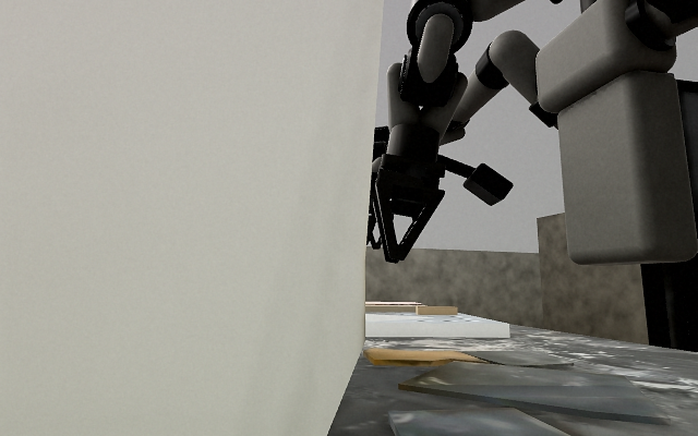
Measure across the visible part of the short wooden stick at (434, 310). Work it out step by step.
Physical span ~ 4.7 cm
Edge pixels: (415, 310), (456, 310)
Apparent span = 456 - 415 = 41 px
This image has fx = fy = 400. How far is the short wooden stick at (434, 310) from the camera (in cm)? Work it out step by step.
Depth = focal length * physical span / apparent span = 400 * 4.7 / 41 = 45.9 cm
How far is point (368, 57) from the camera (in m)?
0.131
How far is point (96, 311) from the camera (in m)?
0.083
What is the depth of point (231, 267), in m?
0.085
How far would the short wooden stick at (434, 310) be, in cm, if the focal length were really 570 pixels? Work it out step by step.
Depth = focal length * physical span / apparent span = 570 * 4.7 / 41 = 65.3 cm
